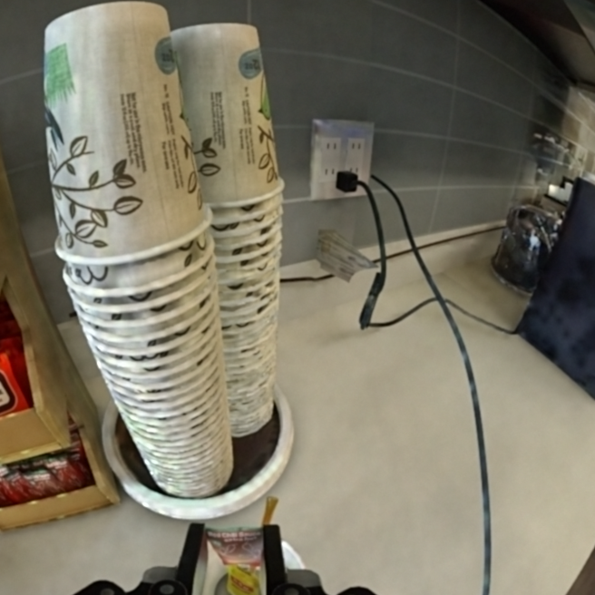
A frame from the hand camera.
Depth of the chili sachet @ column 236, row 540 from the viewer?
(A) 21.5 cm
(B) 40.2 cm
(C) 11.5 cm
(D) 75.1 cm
(C) 11.5 cm
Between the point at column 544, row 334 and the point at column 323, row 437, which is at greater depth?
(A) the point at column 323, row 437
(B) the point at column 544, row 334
(B) the point at column 544, row 334
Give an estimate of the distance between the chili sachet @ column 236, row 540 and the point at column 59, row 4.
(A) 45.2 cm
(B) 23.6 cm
(A) 45.2 cm
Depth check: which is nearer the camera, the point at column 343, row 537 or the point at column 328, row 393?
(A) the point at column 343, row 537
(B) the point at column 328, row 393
(A) the point at column 343, row 537
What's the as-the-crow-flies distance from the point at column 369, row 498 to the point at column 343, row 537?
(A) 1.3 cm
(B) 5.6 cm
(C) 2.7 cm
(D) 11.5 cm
(B) 5.6 cm
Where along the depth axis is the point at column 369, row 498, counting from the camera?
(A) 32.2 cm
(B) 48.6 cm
(A) 32.2 cm
